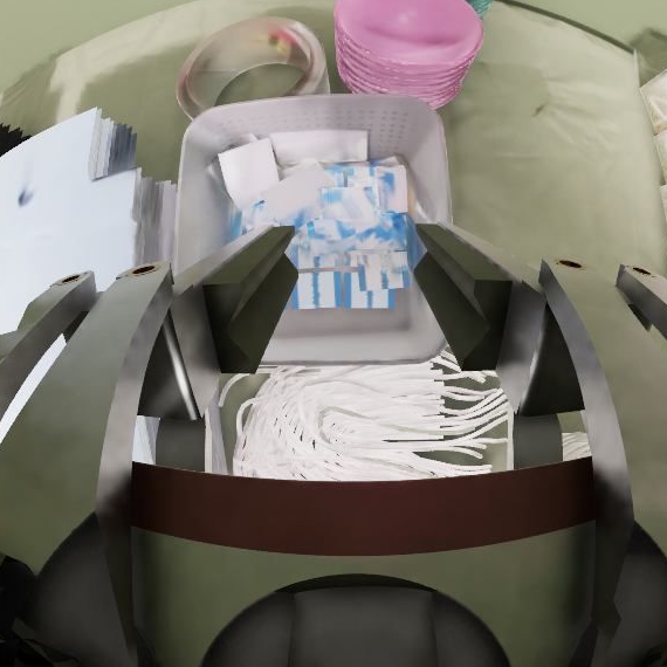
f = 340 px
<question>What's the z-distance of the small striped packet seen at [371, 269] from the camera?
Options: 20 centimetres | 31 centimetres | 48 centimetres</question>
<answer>20 centimetres</answer>
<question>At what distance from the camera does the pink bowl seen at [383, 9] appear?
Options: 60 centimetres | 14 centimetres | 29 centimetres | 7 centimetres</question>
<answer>14 centimetres</answer>
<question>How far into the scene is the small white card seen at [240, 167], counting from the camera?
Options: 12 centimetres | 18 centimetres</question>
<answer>18 centimetres</answer>
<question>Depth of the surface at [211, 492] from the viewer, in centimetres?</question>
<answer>2 centimetres</answer>
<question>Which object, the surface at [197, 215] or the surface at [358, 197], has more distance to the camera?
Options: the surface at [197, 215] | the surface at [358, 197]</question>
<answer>the surface at [358, 197]</answer>
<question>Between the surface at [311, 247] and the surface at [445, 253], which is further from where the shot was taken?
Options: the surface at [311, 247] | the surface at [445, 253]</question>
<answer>the surface at [311, 247]</answer>
